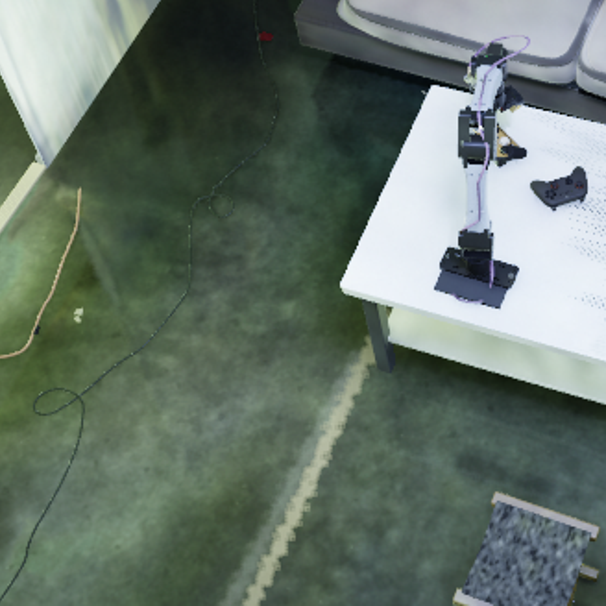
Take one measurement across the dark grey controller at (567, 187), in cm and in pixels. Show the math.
True size ≈ 13.6 cm
Edge pixels: (538, 197), (587, 182)
Size in the image = √((587 - 538)² + (197 - 182)²) = 51 px
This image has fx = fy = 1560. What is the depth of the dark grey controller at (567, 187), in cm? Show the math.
Distance = focal length · true size / size in the image = 1560 · 13.6 / 51 = 416.0 cm
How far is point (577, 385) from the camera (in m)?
4.133
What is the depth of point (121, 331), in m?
4.594
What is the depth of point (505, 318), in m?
3.923
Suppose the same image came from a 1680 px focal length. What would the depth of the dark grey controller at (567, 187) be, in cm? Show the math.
Distance = focal length · true size / size in the image = 1680 · 13.6 / 51 = 448.0 cm
